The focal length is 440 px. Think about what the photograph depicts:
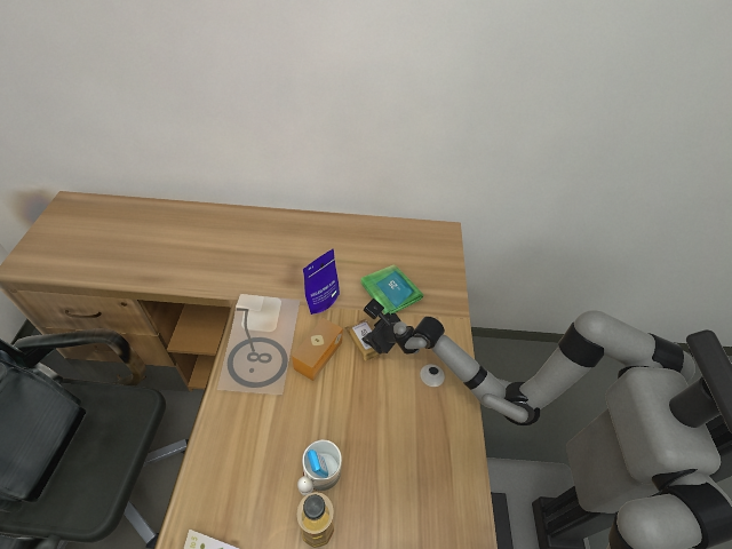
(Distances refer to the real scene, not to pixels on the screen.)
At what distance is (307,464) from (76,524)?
764mm

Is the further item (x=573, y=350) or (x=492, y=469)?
(x=492, y=469)

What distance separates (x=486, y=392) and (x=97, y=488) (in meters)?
1.196

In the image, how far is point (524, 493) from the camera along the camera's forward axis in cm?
162.6

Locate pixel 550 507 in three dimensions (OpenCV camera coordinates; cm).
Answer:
(61.4, 77.4, 145.3)

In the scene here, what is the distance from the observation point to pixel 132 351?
4.906 feet

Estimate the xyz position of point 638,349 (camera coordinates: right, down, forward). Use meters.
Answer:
(0.561, 0.154, 0.899)

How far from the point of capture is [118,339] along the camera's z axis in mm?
1457

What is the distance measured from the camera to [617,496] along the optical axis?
3.096ft

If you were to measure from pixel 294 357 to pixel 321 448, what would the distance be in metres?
0.250

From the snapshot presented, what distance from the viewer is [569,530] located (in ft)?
4.450

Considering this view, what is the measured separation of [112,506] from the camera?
51.22 inches

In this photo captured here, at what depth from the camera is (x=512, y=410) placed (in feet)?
3.376

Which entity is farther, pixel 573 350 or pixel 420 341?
pixel 420 341

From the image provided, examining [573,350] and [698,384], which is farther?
[573,350]

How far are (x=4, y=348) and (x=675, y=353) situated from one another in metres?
1.811

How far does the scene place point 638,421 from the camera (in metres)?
0.818
